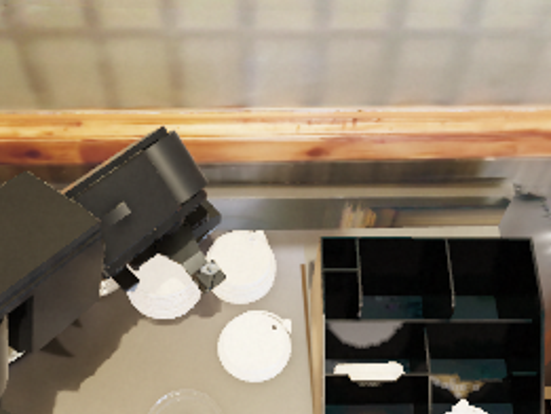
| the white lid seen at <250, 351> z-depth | 998 millimeters. |
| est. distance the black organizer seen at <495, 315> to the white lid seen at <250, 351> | 326 millimeters. |
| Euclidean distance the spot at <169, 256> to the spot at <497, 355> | 442 millimeters. |
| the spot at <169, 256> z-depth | 849 millimeters. |
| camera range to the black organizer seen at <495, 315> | 1049 millimeters. |
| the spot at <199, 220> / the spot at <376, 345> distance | 271 millimeters. |
